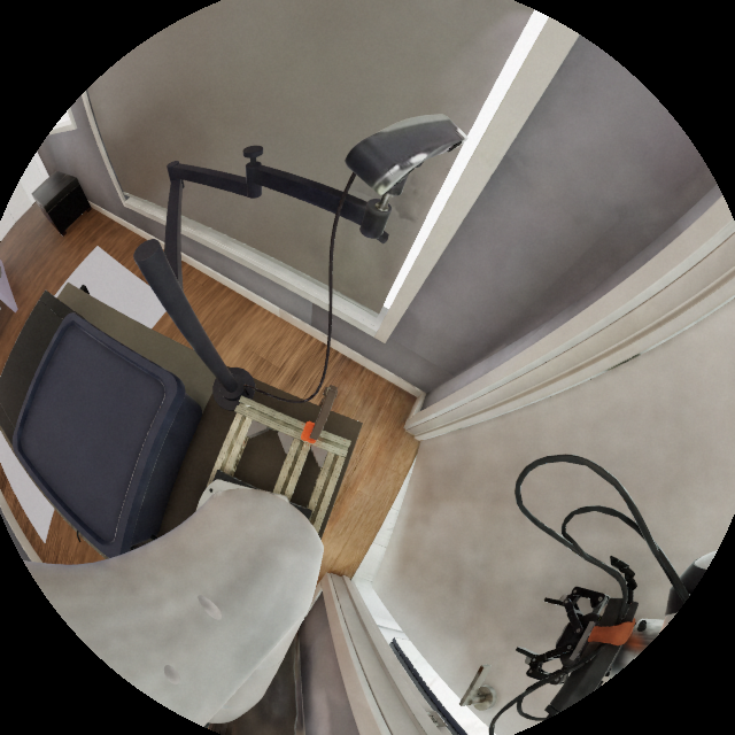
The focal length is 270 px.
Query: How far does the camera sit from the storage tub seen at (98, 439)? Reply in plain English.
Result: Somewhere near 31 cm.
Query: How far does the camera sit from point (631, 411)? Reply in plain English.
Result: Somewhere near 33 cm.
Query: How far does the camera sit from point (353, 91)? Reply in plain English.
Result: Somewhere near 36 cm.
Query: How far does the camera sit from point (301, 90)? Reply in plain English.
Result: Somewhere near 37 cm.
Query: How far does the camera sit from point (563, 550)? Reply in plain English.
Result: Somewhere near 34 cm.
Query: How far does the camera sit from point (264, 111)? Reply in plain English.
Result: Somewhere near 45 cm.
